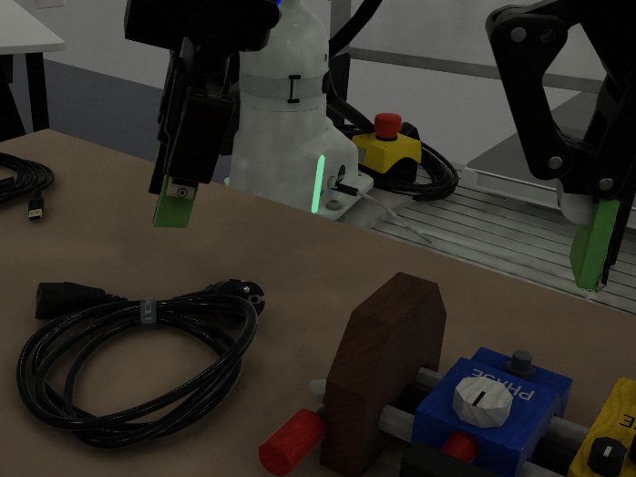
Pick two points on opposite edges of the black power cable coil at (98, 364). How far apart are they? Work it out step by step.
Actual size ≈ 14.9 cm
Opposite edges: (16, 366), (242, 363)
Apparent size = √((242 - 16)² + (366 - 363)²) = 226 px
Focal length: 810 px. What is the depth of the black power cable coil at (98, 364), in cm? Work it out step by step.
Depth = focal length × actual size / apparent size = 810 × 14.9 / 226 = 53.4 cm
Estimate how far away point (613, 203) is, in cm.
28.9
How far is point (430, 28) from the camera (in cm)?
137.5
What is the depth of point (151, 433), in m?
0.46
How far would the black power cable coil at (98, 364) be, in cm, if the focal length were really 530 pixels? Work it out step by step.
Depth = focal length × actual size / apparent size = 530 × 14.9 / 226 = 34.9 cm
